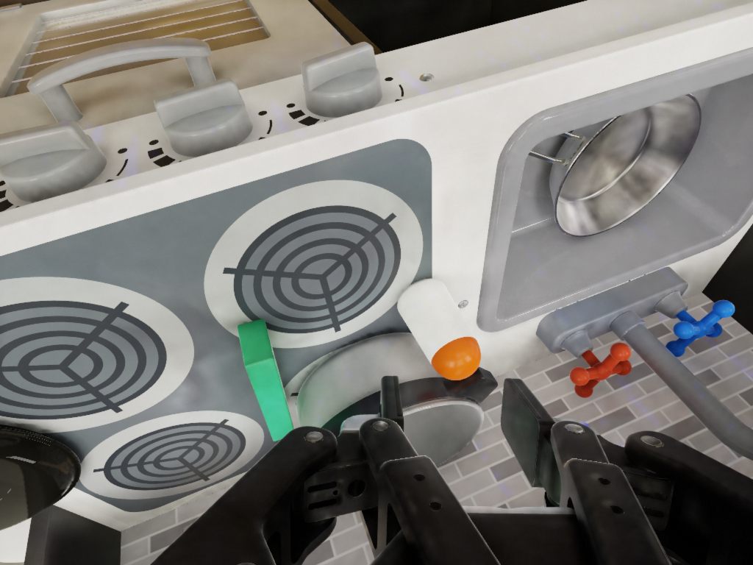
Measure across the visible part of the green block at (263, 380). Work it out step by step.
Physical size ≈ 1.5 cm
Opposite edges: (251, 384), (280, 376)
Size in pixels = sqrt((280 - 251)^2 + (384 - 376)^2) = 30 px
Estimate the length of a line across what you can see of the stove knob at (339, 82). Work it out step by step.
Physical size ≈ 3.9 cm
Opposite edges: (303, 92), (379, 71)
Size in pixels = sqrt((379 - 303)^2 + (92 - 71)^2) = 79 px
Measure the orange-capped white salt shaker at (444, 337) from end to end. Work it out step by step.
Physical size ≈ 6.2 cm
Opposite edges: (413, 283), (467, 377)
Size in pixels = sqrt((467 - 413)^2 + (377 - 283)^2) = 108 px
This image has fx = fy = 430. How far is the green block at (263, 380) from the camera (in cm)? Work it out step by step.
Depth = focal length * physical size / size in pixels = 430 * 1.5 / 30 = 21.5 cm
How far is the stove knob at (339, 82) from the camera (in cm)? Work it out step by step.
Depth = focal length * physical size / size in pixels = 430 * 3.9 / 79 = 21.2 cm
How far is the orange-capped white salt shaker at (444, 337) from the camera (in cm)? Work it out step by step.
Depth = focal length * physical size / size in pixels = 430 * 6.2 / 108 = 24.7 cm
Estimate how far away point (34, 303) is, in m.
0.18
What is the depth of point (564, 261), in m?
0.36
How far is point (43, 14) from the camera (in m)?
0.41
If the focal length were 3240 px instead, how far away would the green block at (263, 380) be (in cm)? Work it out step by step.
Depth = focal length * physical size / size in pixels = 3240 * 1.5 / 30 = 162.0 cm
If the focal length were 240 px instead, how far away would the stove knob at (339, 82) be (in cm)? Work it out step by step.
Depth = focal length * physical size / size in pixels = 240 * 3.9 / 79 = 11.8 cm
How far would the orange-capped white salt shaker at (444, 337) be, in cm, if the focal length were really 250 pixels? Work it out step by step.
Depth = focal length * physical size / size in pixels = 250 * 6.2 / 108 = 14.4 cm
